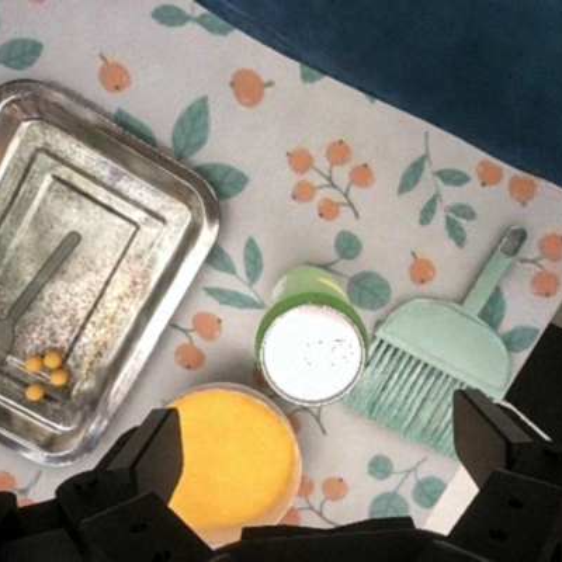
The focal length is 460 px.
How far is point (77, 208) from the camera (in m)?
0.35
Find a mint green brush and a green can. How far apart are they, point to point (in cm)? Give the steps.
Mint green brush: pixel (409, 322), depth ≈ 35.8 cm
Green can: pixel (306, 344), depth ≈ 22.2 cm
Difference in the image plane ≈ 7.9 cm
Depth difference = 35.8 − 22.2 = 13.6 cm
Straight-line distance = √(difference in the image plane² + depth difference²) = √(7.9² + 13.6²) = 15.7 cm
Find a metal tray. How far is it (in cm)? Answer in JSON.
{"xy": [48, 155], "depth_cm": 34.1}
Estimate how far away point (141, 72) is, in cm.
33.6
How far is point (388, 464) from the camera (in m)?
0.38
